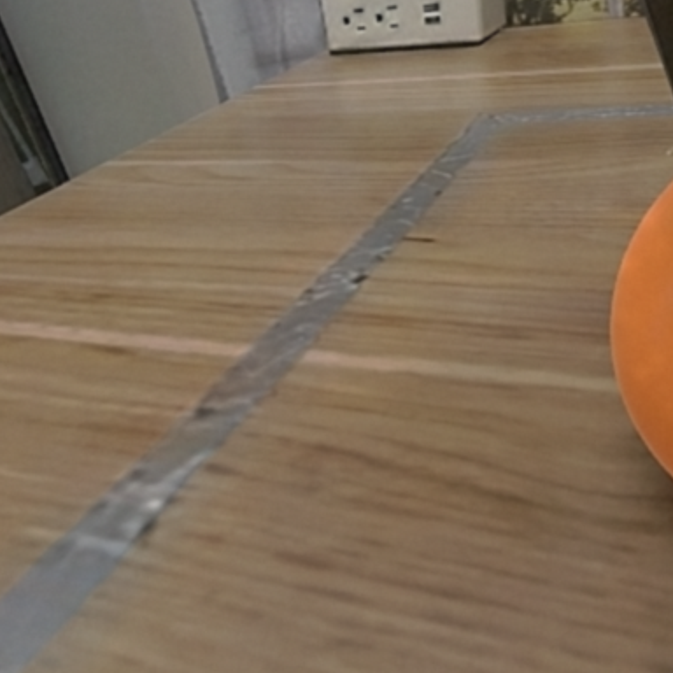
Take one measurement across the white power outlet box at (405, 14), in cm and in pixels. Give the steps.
Actual size ≈ 15.2 cm
Edge pixels: (322, 24), (504, 4)
Size in pixels = √((504 − 322)² + (24 − 4)²) = 183 px
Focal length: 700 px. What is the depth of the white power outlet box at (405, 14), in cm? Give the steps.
Depth = focal length × actual size ÷ size in pixels = 700 × 15.2 ÷ 183 = 58.1 cm
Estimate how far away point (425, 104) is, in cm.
43.4
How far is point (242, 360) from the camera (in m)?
0.213
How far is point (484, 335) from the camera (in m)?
0.207
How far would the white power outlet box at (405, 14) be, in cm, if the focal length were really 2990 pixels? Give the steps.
Depth = focal length × actual size ÷ size in pixels = 2990 × 15.2 ÷ 183 = 248.3 cm
